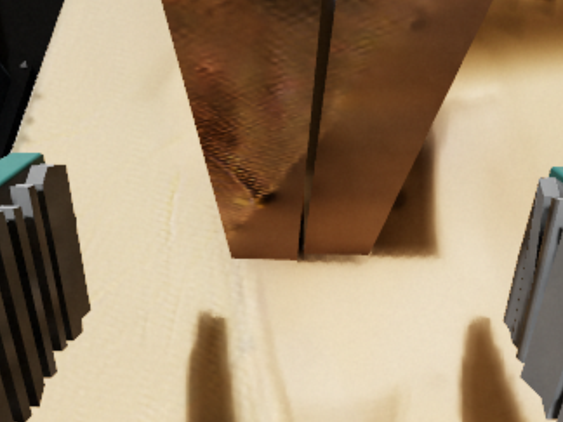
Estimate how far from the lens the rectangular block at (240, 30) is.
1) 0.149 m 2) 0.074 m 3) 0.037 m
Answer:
2) 0.074 m
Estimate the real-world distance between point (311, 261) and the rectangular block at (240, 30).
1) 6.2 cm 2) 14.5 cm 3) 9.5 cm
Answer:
3) 9.5 cm
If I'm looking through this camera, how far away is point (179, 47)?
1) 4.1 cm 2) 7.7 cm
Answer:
2) 7.7 cm
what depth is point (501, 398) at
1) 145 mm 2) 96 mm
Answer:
1) 145 mm
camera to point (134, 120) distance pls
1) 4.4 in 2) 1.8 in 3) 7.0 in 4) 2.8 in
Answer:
3) 7.0 in
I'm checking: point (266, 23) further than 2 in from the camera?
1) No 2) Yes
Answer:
2) Yes
